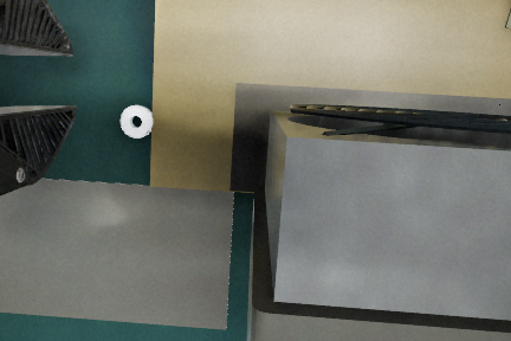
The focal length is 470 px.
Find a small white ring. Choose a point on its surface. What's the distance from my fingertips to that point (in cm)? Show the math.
Where the fingertips would meet: at (47, 95), depth ≈ 19.1 cm
Small white ring: at (146, 126), depth ≈ 22.5 cm
Forward = object depth - fingertip depth = 22.5 - 19.1 = 3.4 cm
Right of the fingertips ≈ 3.5 cm
Down from the fingertips ≈ 0.9 cm
Total distance = sqrt(forward^2 + right^2 + down^2) = sqrt(3.4^2 + 3.5^2 + 0.9^2) = 5.0 cm
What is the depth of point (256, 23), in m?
0.216
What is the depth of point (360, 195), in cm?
10.2
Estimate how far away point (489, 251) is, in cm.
10.2
